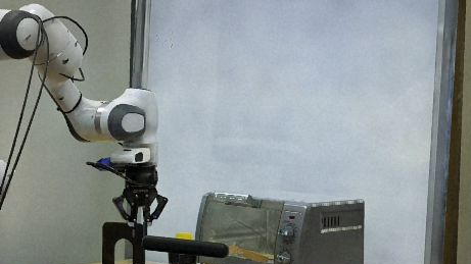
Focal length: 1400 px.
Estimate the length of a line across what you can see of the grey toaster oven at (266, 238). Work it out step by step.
Physical span ~ 43.9 cm
Endpoints: (195, 232), (363, 248)
Span in pixels = sqrt((363 - 195)**2 + (248 - 232)**2) = 169 px
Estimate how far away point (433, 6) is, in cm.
347.2
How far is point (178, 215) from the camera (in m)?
4.006
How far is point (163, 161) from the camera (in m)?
4.039
